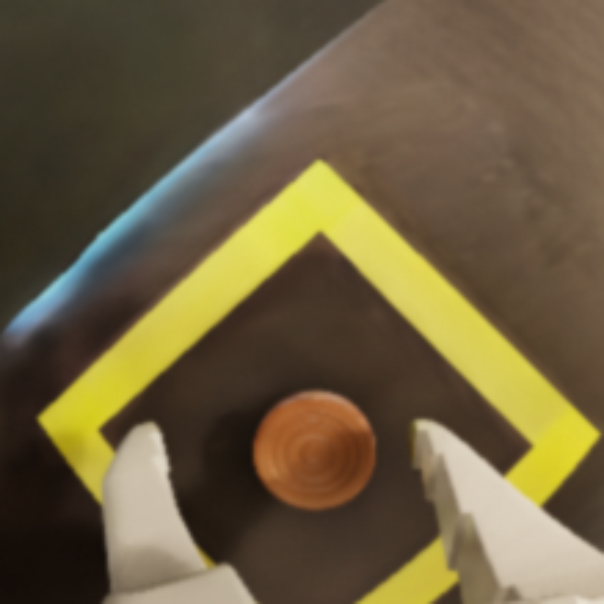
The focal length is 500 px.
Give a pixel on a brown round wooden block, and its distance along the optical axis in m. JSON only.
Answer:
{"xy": [310, 434], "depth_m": 0.132}

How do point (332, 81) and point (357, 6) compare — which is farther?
point (332, 81)

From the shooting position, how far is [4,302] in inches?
5.45

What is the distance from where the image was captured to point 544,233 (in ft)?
0.491

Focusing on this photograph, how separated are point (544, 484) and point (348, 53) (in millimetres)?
160

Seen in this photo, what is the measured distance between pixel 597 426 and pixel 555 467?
1.9 centimetres

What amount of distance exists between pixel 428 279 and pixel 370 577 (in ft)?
0.320

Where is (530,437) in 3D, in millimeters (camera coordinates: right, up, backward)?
(70, -45, -145)

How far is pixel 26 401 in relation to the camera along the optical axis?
15.7 cm

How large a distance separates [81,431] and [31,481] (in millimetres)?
30

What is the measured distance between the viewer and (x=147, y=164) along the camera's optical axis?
0.133 meters

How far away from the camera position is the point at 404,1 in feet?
0.524

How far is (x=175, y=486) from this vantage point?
0.498 feet

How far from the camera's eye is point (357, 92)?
0.158 m

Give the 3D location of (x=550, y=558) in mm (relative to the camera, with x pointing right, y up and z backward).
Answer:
(37, -42, -65)

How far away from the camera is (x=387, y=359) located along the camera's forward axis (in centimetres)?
15.0
